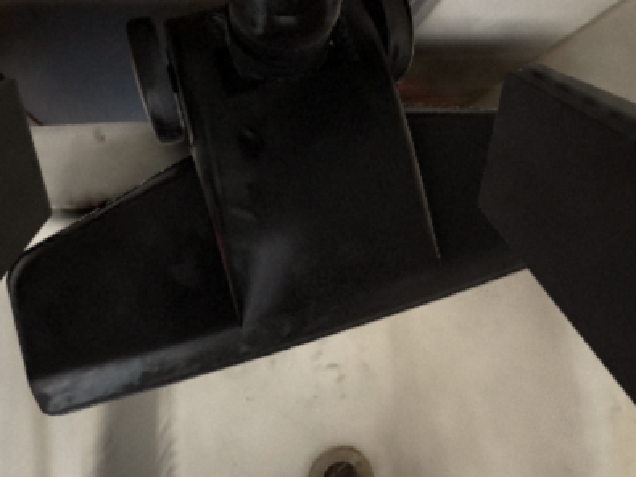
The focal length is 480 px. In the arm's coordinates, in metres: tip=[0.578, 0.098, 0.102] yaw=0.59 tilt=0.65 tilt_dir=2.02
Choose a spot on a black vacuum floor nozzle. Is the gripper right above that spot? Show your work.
Black vacuum floor nozzle: at (242, 245)
Where the gripper would land: (244, 207)
Error right in the picture ≈ -0.001 m
Error up in the picture ≈ -0.014 m
Picture right, in the arm's axes = (cos(yaw), sin(yaw)) = (cos(0.59), sin(0.59)) = (0.831, 0.556)
Picture up, in the arm's axes = (-sin(yaw), cos(yaw)) = (-0.556, 0.831)
Move = error right × picture right + error up × picture up = -0.001 × (0.831, 0.556) + (-0.014) × (-0.556, 0.831) = (0.007, -0.012) m
Goal = tip + move = (0.578, 0.098) + (0.007, -0.012) = (0.585, 0.086) m
Length of the move = √(0.007² + (-0.012)²) = 0.014 m
Lined up (within 0.02 m)? 0.014 < 0.02, so yes
